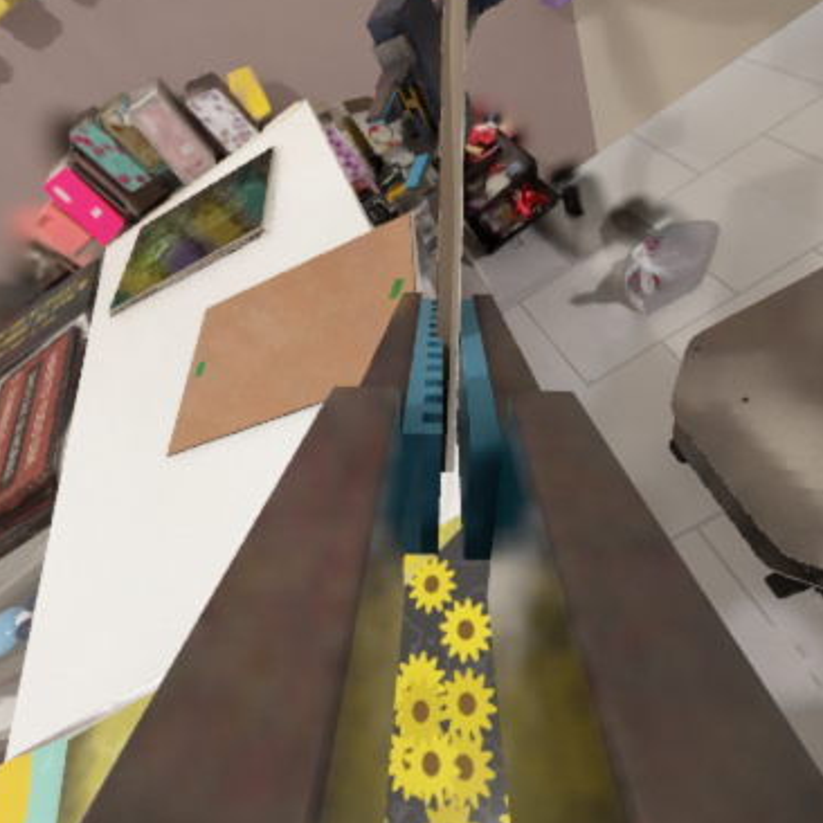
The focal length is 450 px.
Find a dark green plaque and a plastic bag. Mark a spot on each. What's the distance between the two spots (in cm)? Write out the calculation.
Dark green plaque: at (178, 243), depth ~ 68.1 cm
Plastic bag: at (671, 266), depth ~ 129.4 cm
Gap across the image ~ 105.5 cm
Depth gap = 129.4 - 68.1 = 61.3 cm
Total distance = sqrt(gap across the image**2 + depth gap**2) = sqrt(105.5**2 + 61.3**2) = 122.0 cm
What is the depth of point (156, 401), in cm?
52.2
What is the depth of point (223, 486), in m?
0.407
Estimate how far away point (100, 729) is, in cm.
25.6
